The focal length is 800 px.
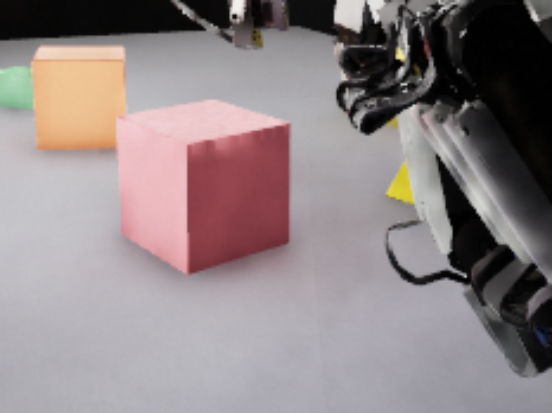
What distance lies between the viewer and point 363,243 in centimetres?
39.3

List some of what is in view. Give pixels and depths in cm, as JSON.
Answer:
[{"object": "red cube block", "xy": [174, 207], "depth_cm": 34.8}, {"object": "orange cube block", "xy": [74, 112], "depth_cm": 51.5}]

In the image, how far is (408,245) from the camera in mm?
392

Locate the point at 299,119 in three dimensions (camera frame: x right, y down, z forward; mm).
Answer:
(18, -67, 613)

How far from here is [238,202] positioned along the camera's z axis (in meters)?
0.358

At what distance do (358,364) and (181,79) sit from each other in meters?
0.501

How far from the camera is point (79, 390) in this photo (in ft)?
0.881

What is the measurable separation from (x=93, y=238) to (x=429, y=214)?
0.207 metres

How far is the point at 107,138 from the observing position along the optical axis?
1.722 feet

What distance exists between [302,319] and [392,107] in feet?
0.568

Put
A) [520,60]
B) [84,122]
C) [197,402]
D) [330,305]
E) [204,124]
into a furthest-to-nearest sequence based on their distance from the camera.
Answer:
1. [84,122]
2. [204,124]
3. [330,305]
4. [197,402]
5. [520,60]

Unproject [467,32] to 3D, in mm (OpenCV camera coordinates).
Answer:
(36, -33, 150)

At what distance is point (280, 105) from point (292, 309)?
351mm

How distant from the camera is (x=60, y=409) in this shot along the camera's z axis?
258 millimetres

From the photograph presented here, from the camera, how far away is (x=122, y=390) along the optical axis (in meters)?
0.270

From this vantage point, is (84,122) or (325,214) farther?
(84,122)

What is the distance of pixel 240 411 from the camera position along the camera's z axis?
0.860ft

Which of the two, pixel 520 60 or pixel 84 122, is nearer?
pixel 520 60
